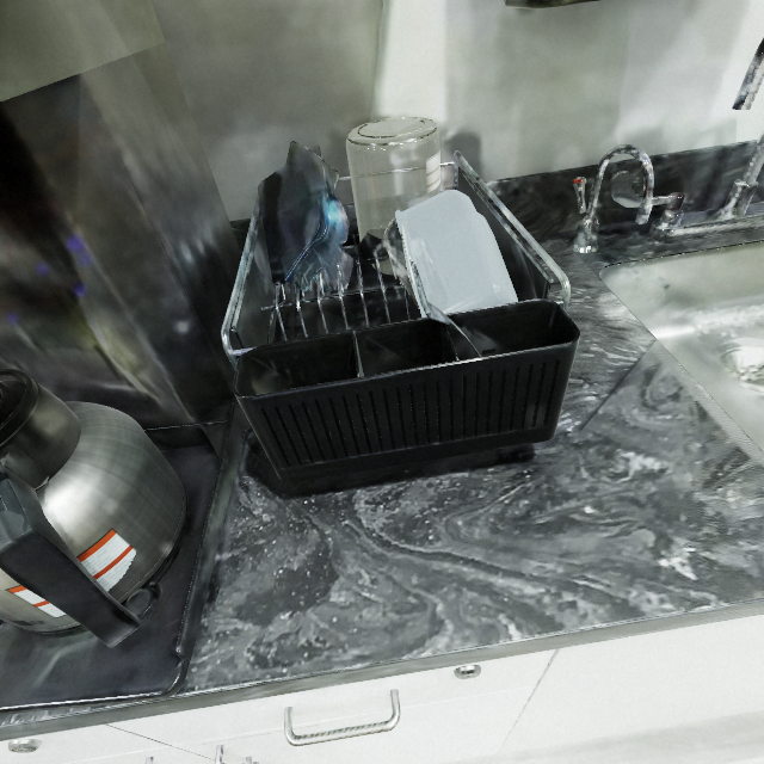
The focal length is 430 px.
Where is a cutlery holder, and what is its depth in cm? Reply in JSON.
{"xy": [369, 404], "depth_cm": 32.4}
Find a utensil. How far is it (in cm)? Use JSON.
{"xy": [432, 314], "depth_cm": 32.3}
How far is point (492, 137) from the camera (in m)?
0.644
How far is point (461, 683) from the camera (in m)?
0.420
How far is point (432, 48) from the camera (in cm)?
56.3
